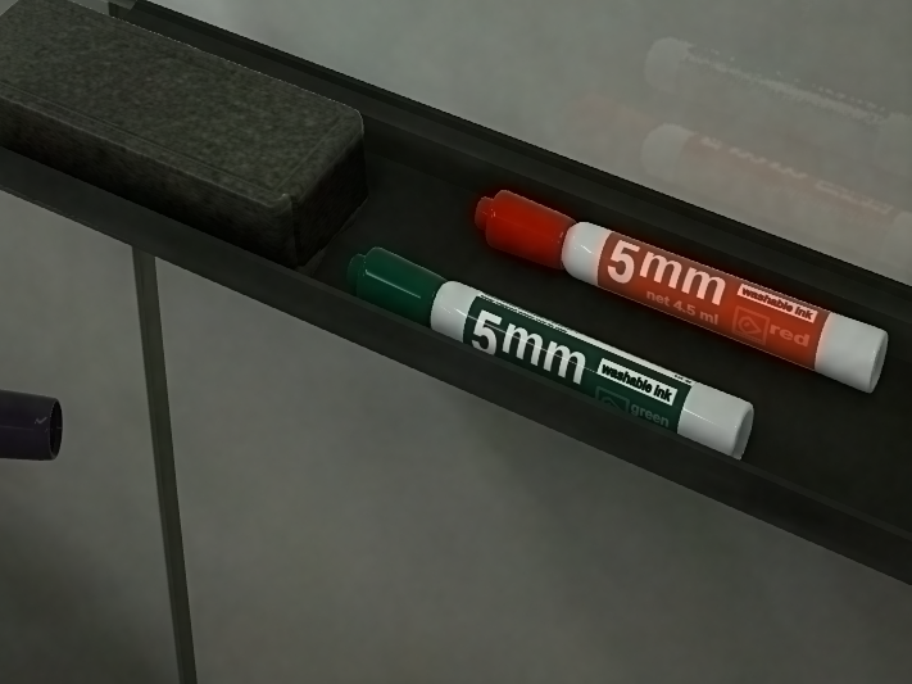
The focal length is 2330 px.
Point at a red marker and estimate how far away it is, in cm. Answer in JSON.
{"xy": [630, 259], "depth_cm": 64.5}
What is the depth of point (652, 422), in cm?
61.1
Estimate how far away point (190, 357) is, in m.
0.852
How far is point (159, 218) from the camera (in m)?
0.676
